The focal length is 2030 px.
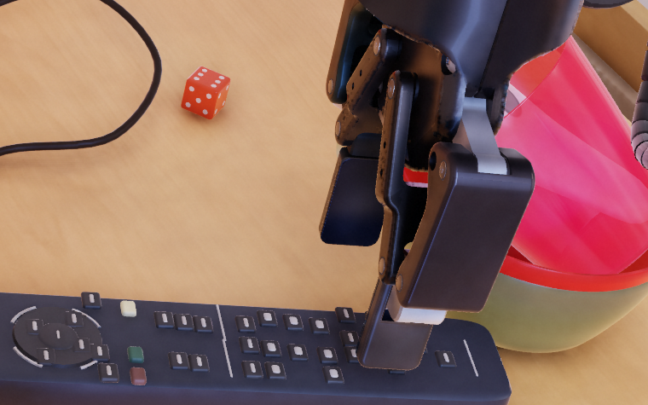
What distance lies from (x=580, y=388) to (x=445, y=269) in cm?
17.6

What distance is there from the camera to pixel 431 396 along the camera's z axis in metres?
0.715

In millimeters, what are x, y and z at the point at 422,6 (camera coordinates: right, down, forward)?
(30, -59, 611)

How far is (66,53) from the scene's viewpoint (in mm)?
890

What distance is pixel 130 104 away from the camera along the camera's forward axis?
0.869m

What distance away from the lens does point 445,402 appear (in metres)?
0.716

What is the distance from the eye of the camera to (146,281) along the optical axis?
774 mm

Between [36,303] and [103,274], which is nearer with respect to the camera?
[36,303]

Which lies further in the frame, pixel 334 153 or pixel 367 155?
pixel 334 153

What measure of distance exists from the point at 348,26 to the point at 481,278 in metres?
0.126

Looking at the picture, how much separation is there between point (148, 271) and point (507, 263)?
13.9cm

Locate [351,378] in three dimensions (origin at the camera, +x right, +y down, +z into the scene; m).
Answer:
(0.010, 0.062, 0.711)

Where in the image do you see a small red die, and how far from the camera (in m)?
(206, 102), 0.867 m

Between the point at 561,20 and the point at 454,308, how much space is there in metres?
0.096

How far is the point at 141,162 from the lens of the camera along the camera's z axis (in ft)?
2.743

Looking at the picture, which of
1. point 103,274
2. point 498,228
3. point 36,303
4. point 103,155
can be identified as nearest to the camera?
point 498,228

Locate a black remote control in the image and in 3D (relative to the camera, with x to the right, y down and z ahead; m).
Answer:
(3, 366), at (-0.106, 0.054, 0.675)

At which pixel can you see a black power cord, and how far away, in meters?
[105, 139], 0.815 meters

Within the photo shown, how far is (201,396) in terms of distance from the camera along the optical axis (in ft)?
2.270

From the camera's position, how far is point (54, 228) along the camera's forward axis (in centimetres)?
78.7
